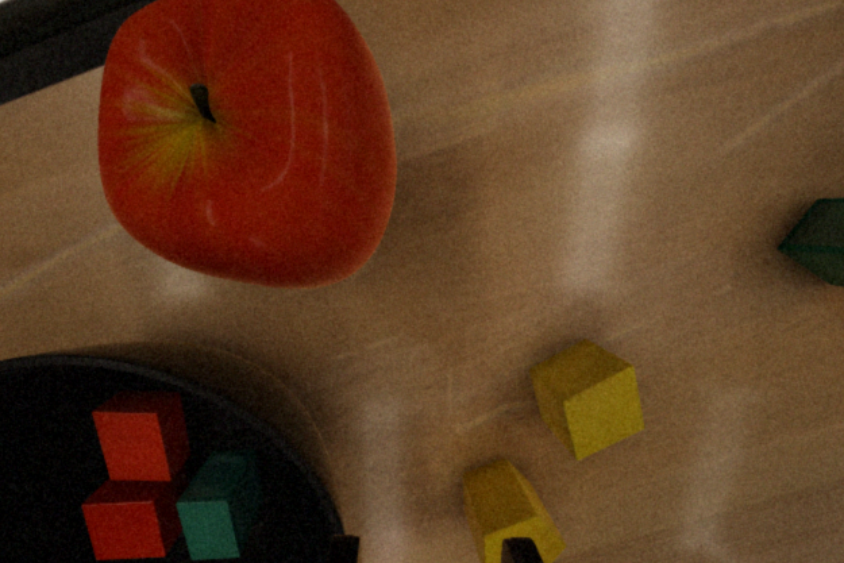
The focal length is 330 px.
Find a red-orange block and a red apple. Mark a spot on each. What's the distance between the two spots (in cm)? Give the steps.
Red-orange block: pixel (135, 420), depth ≈ 14.9 cm
Red apple: pixel (232, 60), depth ≈ 6.7 cm
Difference in the image plane ≈ 13.1 cm
Depth difference = 14.9 − 6.7 = 8.2 cm
Total distance = √(difference in the image plane² + depth difference²) = √(13.1² + 8.2²) = 15.5 cm
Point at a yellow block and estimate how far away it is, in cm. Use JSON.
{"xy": [590, 385], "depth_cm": 14.2}
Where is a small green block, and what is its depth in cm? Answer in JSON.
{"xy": [224, 531], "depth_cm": 14.9}
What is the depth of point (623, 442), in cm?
19.0
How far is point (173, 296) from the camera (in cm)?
16.0
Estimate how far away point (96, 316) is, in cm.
16.1
